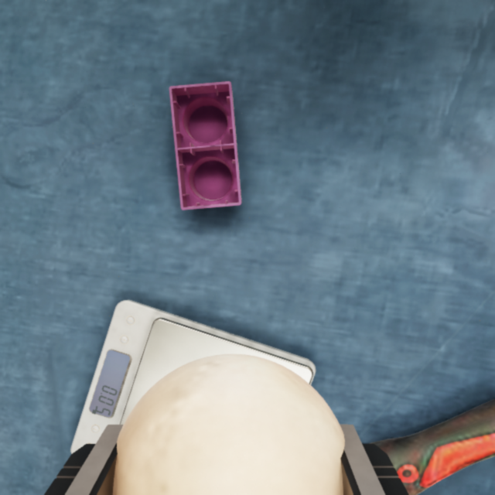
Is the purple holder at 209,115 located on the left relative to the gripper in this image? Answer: Yes
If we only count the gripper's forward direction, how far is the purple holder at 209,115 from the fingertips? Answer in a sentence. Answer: In the pointing direction, the distance still to close between the jaws and the purple holder at 209,115 is 16.1 cm.
